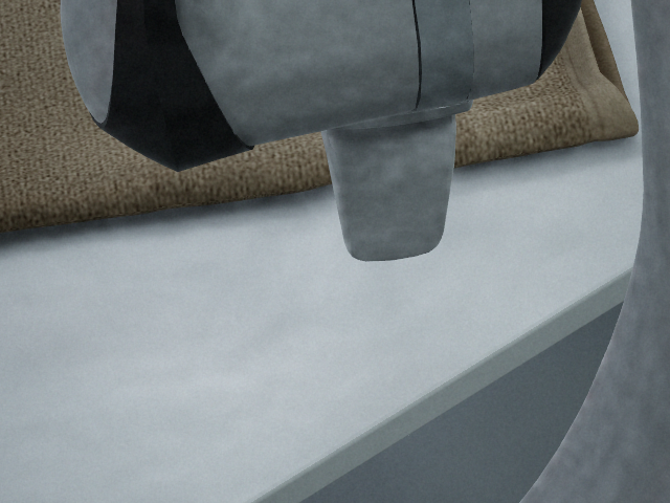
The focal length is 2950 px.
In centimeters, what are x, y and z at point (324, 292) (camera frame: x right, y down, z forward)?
(-0.5, 1.8, 126.2)

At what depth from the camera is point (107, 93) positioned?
1.002 m

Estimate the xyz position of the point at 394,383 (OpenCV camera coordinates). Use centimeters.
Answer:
(2.5, 5.5, 123.2)

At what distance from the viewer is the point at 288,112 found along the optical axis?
1.009m

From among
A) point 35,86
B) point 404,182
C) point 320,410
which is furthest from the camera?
point 35,86

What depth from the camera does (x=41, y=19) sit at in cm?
134.9

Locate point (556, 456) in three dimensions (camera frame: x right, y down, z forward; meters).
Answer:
(0.056, 0.051, 0.741)

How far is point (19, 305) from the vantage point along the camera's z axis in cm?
126.0

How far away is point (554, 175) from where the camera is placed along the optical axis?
51.22 inches

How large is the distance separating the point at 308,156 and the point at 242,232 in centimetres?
4.4

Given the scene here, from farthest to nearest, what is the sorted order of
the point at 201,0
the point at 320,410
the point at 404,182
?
the point at 320,410
the point at 404,182
the point at 201,0

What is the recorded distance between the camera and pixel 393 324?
125.1cm

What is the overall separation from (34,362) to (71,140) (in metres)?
0.114

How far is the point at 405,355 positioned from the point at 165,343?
101 mm

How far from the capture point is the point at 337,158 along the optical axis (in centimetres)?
112.9

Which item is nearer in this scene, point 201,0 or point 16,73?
point 201,0

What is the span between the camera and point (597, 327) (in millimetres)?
2234

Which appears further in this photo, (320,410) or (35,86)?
(35,86)

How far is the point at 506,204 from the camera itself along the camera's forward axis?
129.1cm

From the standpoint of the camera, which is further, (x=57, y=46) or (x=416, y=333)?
(x=57, y=46)

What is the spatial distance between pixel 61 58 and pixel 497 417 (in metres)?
0.909

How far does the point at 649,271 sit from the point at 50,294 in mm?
591

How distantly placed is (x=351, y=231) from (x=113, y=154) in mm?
176
